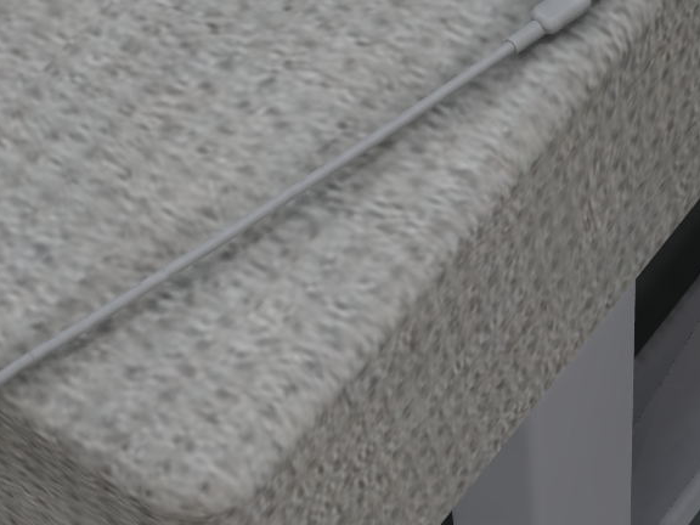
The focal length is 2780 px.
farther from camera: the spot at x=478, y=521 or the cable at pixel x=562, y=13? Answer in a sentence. Depth comparison of the spot at x=478, y=521 and the cable at pixel x=562, y=13: the farther is the spot at x=478, y=521.
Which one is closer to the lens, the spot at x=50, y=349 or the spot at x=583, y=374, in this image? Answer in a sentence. Looking at the spot at x=50, y=349 and the spot at x=583, y=374, what sits nearer the lens is the spot at x=50, y=349.
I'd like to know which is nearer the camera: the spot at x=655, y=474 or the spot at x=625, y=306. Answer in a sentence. Of the spot at x=655, y=474 and the spot at x=625, y=306, the camera is closer to the spot at x=625, y=306.
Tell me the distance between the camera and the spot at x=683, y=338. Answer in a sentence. The distance between the lens and the spot at x=683, y=338 is 4.7 ft.
